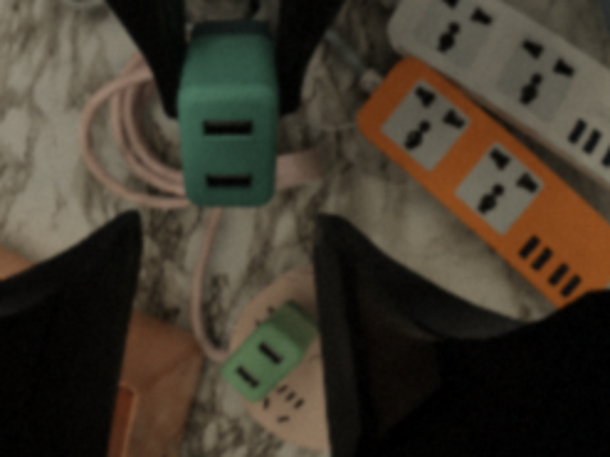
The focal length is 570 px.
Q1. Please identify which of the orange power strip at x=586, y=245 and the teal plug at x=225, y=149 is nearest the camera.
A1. teal plug

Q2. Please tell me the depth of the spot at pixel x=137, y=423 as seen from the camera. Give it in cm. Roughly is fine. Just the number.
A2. 28

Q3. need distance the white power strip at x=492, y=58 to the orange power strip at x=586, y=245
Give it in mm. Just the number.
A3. 107

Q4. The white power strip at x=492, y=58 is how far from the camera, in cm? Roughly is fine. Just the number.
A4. 27

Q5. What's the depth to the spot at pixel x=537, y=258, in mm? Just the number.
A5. 283

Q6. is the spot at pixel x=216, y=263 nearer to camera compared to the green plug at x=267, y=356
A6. no

